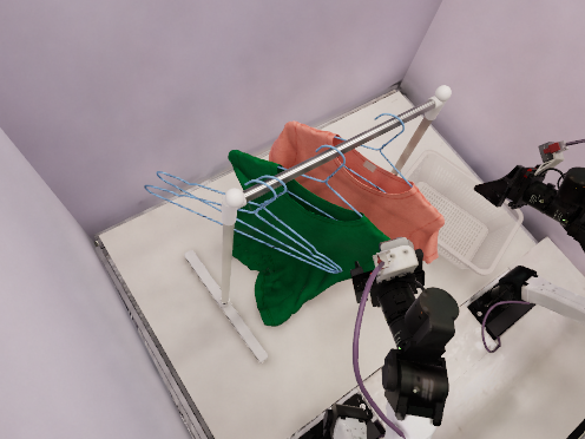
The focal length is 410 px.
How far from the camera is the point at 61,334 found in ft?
1.392

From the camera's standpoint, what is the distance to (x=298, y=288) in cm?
111.8

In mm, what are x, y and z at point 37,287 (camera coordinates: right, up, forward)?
(-265, -71, 432)

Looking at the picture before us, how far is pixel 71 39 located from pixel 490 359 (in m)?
1.194

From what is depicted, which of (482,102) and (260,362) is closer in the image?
(260,362)

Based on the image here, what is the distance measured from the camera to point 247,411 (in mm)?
987

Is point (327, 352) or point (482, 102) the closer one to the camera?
point (327, 352)

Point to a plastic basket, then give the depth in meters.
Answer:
(487, 224), 1.302 meters

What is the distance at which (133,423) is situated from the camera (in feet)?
1.670

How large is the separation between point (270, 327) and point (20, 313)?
78.6 cm

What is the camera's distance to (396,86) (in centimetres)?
156.3

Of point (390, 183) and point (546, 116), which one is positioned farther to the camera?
point (546, 116)

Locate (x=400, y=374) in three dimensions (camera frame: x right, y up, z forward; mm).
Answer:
(147, -212, 552)

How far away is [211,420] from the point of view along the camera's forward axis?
0.969 meters

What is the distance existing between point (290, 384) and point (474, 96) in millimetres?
1033

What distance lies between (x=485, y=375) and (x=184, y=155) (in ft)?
3.282

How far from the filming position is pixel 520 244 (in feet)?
4.246

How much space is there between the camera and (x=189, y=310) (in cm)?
107.9
